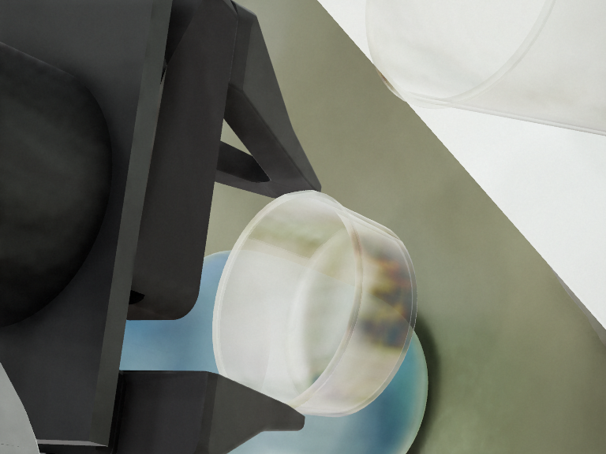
<question>Estimate how far from the lens the small clear cup @ x=278, y=321 is. (in metres) Leave out the unit.</question>
<answer>0.531</answer>
<question>Tell me how far it is between the small clear cup @ x=278, y=321 and the point at x=160, y=282. (in metres) Leave out the unit.</question>
<answer>0.117</answer>
<question>How far is the point at x=279, y=119 from where the picture was taken? (in metres) Leave out the unit.</question>
<answer>0.469</answer>
